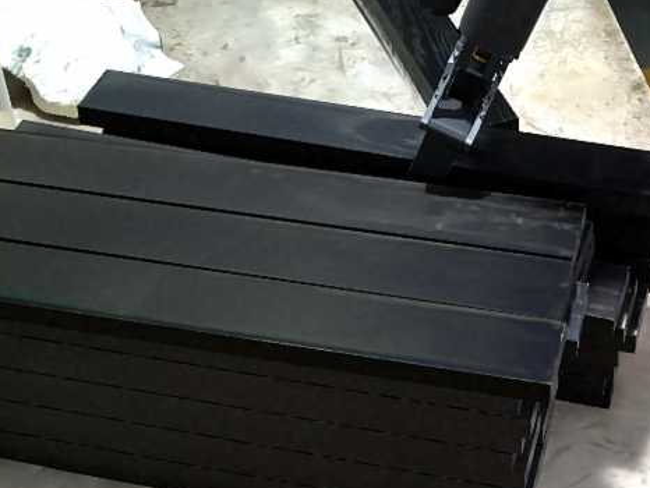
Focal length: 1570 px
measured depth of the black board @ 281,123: 103.1 centimetres
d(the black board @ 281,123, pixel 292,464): 23.2 centimetres
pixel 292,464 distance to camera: 93.3 centimetres
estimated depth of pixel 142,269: 91.6 centimetres
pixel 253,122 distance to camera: 103.3 centimetres
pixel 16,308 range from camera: 90.6 centimetres
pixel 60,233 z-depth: 94.6 centimetres
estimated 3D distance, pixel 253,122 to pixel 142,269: 16.2 centimetres
